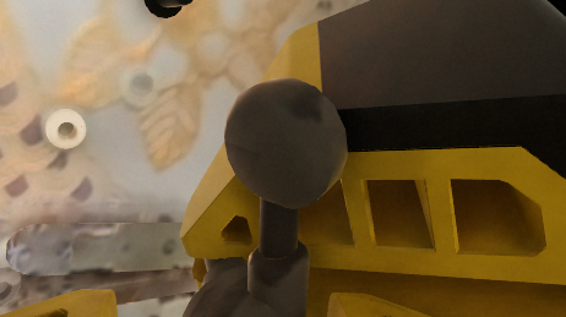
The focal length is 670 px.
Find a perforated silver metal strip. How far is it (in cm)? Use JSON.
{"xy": [145, 242], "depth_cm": 20.2}
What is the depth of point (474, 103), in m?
0.07
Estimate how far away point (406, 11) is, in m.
0.10
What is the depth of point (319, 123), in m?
0.07
